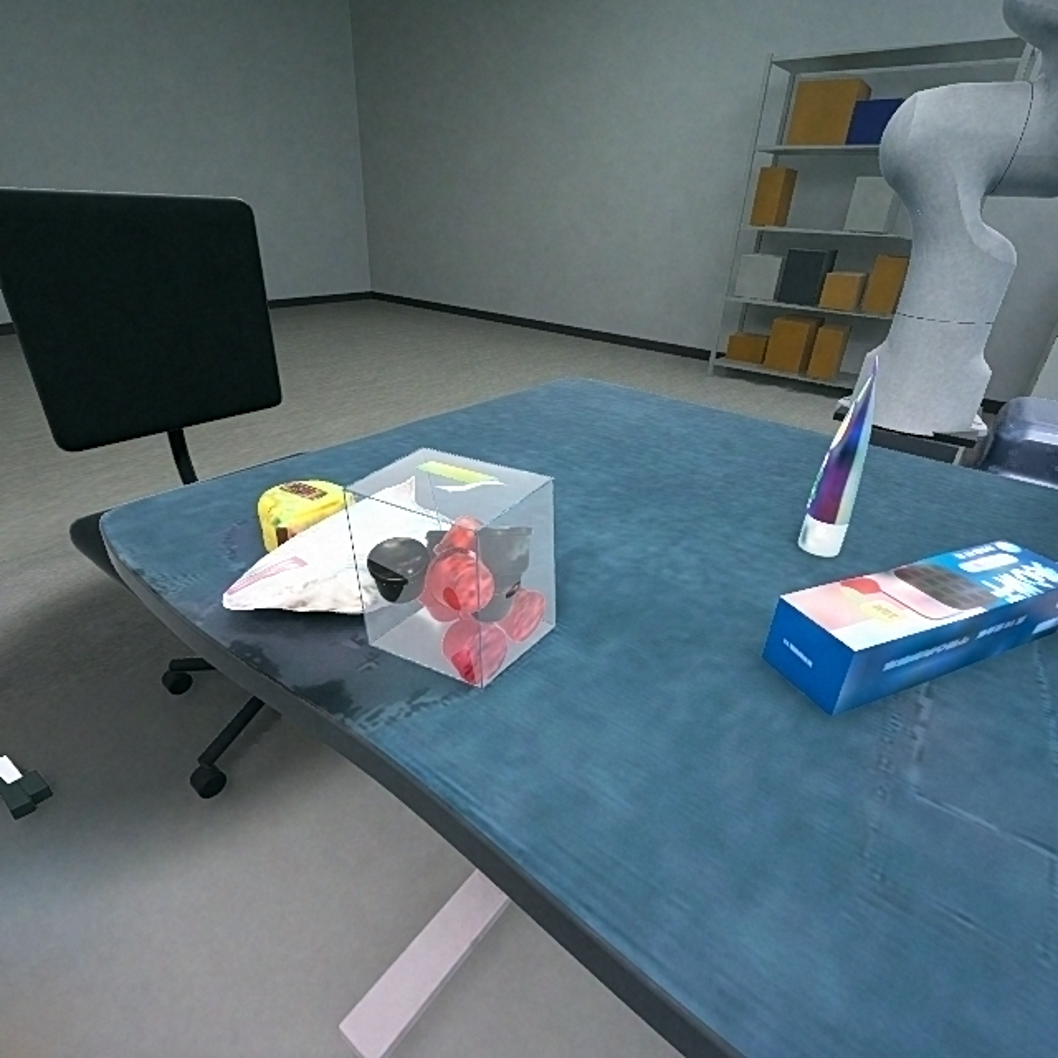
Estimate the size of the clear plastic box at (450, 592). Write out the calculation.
True size: about 13.0 cm
Edges: (447, 453), (452, 677)
Size in pixels = sqrt((452 - 447)^2 + (677 - 453)^2) = 224 px
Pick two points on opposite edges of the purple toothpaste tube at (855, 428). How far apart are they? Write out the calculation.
True size: about 12.7 cm
Edges: (824, 522), (877, 364)
Size in pixels = sqrt((877 - 824)^2 + (522 - 364)^2) = 167 px
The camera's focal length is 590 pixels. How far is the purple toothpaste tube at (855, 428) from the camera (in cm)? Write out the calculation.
Distance = focal length * true size / size in pixels = 590 * 12.7 / 167 = 44.9 cm
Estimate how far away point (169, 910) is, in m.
0.928
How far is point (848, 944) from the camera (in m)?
0.230
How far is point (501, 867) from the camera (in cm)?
25.8
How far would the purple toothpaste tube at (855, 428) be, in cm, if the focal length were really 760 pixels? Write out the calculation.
Distance = focal length * true size / size in pixels = 760 * 12.7 / 167 = 57.8 cm
